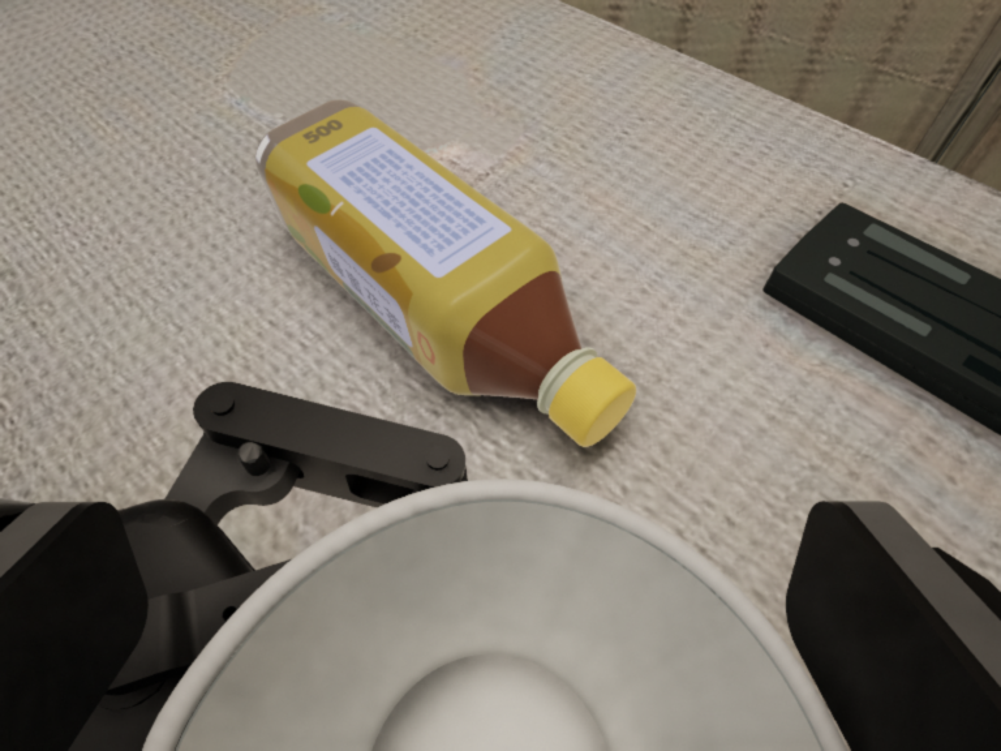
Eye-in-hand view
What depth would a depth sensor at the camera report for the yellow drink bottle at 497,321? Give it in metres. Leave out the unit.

0.216

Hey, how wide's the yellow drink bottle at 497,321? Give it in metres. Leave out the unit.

0.074

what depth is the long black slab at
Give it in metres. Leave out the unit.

0.243

